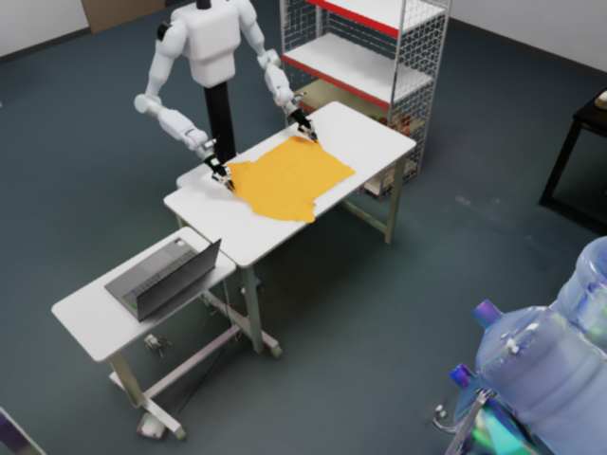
> Guess how far the grey laptop at column 182, row 267 is from the lens.
6.0 feet
> Give me the range from the camera to the surface at column 144, row 317.
6.3 feet
> Tell me the distance between the camera and the surface at column 116, row 301.
6.6 feet
> For this photo, is the surface at column 321, row 171 or the surface at column 145, row 224 closer to the camera?
the surface at column 321, row 171
> I want to know how far the surface at column 143, row 239 is from the camera.
10.8 feet
> Report the depth value at the surface at column 194, row 318.
9.4 feet
> From the camera, how far is the surface at column 198, row 213?
7.7 feet
